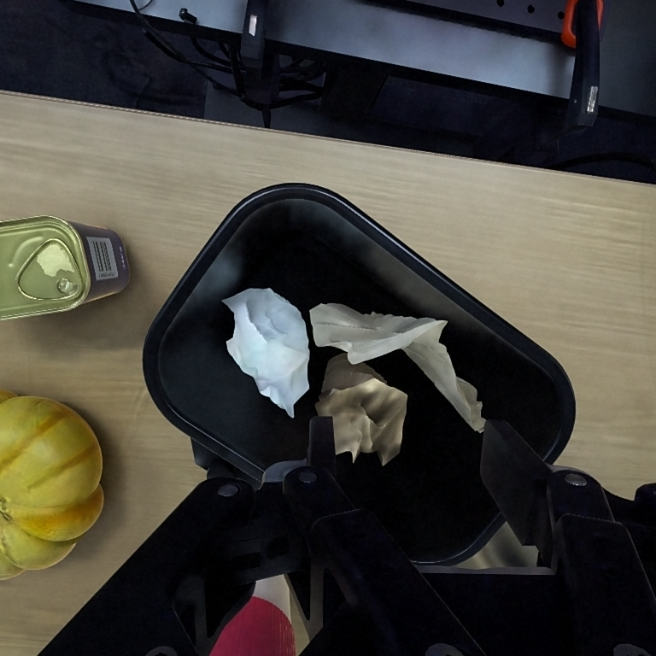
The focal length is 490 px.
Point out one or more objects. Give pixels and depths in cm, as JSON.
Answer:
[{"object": "brown crumpled paper", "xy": [377, 408], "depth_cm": 26.6}, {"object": "white crumpled paper", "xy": [280, 355], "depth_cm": 25.3}, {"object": "crumpled pale paper", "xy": [372, 332], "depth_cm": 24.5}]

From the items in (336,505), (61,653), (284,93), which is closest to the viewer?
(61,653)

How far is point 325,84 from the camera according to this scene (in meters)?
0.53

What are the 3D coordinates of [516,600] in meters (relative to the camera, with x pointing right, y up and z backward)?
(0.032, -0.046, -0.083)

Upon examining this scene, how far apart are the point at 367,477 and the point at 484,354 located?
0.351 ft

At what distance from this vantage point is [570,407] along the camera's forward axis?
9.05 inches

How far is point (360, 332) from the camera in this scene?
246 mm

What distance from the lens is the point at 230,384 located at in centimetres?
28.9

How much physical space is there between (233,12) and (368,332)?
30.0cm

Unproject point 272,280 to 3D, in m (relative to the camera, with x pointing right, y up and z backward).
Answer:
(-0.042, 0.036, -0.374)

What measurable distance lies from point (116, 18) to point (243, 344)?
31.8cm

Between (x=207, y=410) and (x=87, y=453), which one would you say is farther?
(x=87, y=453)

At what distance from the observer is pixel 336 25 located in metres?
0.39

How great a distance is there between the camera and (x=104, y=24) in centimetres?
108.1

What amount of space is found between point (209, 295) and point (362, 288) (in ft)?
0.49

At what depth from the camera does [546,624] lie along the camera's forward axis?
7.8 centimetres

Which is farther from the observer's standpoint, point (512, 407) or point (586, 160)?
point (586, 160)

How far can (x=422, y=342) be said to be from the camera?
23.4 cm
